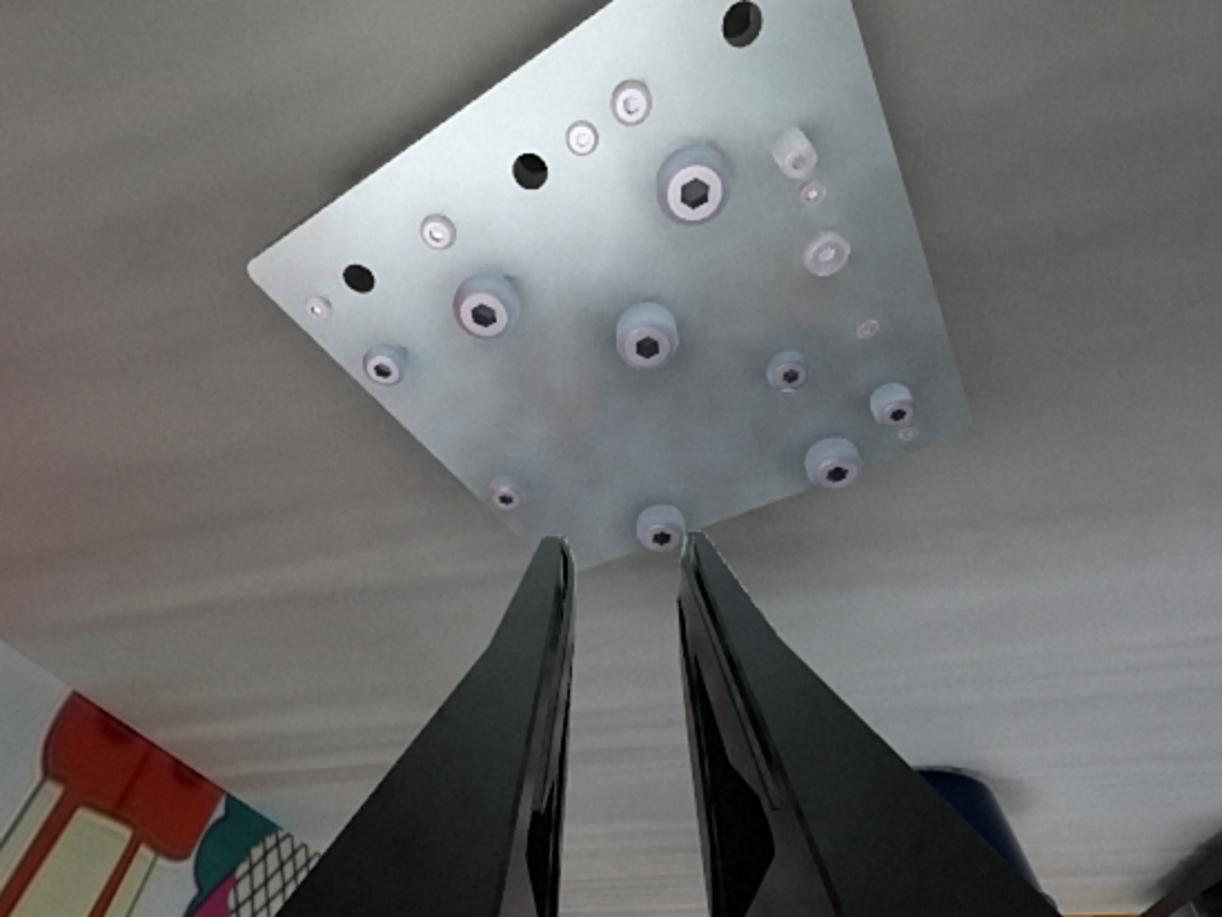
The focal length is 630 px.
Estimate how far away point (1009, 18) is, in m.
0.12
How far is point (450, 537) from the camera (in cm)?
23.3
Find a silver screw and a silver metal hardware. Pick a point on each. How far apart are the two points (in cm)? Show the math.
Silver screw: at (644, 348), depth ≈ 12.5 cm
Silver metal hardware: at (486, 352), depth ≈ 13.3 cm
Difference in the image plane ≈ 3.3 cm
Depth difference = 13.3 − 12.5 = 0.8 cm
Distance = √(difference in the image plane² + depth difference²) = √(3.3² + 0.8²) = 3.4 cm
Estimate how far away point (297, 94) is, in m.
0.14
